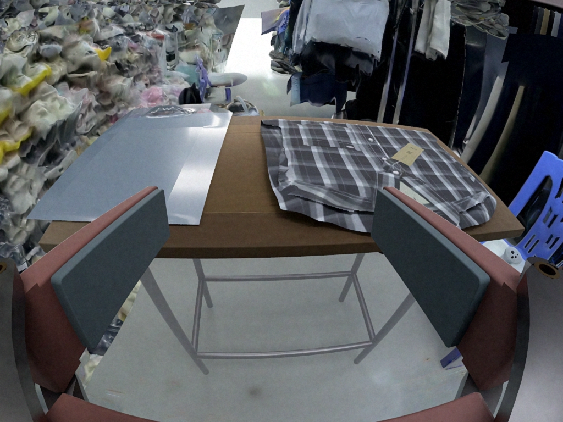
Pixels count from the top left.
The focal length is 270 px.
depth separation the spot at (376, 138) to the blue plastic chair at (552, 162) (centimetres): 11.4
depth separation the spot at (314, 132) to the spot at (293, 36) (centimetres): 47.7
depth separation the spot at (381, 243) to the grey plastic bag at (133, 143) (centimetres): 38.7
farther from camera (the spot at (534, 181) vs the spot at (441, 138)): spot at (441, 138)
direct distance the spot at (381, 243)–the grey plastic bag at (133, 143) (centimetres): 53.6
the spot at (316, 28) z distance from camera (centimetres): 85.4
